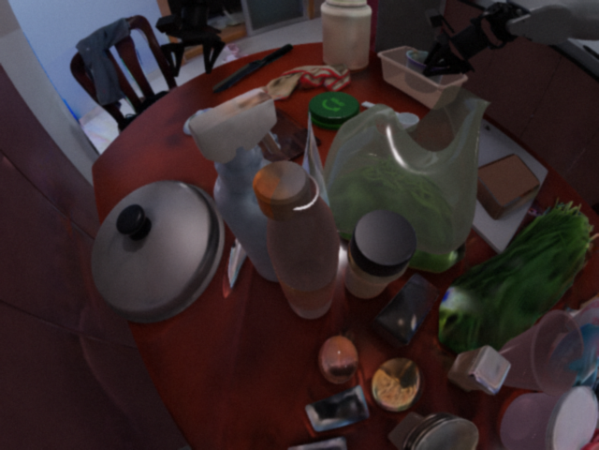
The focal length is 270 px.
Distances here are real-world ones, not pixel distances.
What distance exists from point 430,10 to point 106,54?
124.3cm

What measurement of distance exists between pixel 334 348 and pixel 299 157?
12.44 inches

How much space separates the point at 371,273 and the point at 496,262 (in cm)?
22.2

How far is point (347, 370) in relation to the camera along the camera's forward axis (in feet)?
0.826

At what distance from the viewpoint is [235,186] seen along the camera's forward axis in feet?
0.626

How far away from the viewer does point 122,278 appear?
317 mm

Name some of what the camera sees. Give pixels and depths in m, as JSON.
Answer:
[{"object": "beige tea towel", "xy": [332, 83], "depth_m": 0.554}, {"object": "steel pot lid", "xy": [156, 281], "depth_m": 0.317}, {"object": "round golden disc", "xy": [392, 389], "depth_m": 0.256}]

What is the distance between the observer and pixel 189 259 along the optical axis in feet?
1.102

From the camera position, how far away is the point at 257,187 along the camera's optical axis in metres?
0.144

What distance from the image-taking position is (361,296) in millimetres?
319

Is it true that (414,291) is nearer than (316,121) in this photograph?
Yes

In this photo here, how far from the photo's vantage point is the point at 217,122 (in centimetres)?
14.9

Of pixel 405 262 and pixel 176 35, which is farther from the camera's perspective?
pixel 176 35

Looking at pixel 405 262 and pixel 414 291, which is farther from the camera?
pixel 414 291

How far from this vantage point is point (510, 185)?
0.358m

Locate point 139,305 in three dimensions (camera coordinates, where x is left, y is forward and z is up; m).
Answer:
(0.213, 0.307, -0.107)

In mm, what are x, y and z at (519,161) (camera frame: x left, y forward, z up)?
(-418, 384, 120)

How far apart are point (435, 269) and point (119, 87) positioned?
134.2 cm
